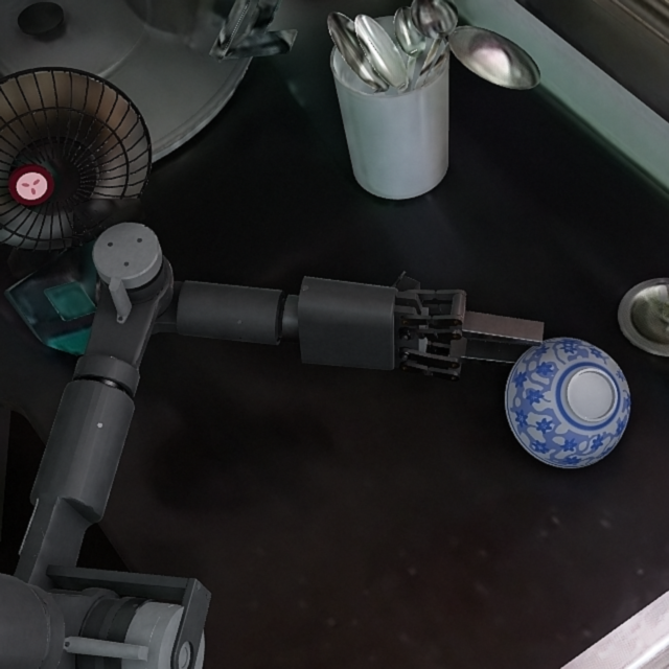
How far is the spot at pixel column 48, row 458 from me, looking through this camera?
1.14 meters
Looking at this photo, is the spot at pixel column 596, row 239 or the spot at pixel column 50, row 73 farther from where the picture was taken?
the spot at pixel column 596, row 239
what is the distance from camera to the spot at pixel column 458, row 232 minus the distance to the spot at pixel column 482, row 560
0.22 meters
Say whether the spot at pixel column 152, row 208 sits closer to the lens than the spot at pixel column 371, row 436 does.
nope
How far is the spot at pixel column 50, row 73 to the spot at pixel column 458, row 232?
0.45 meters
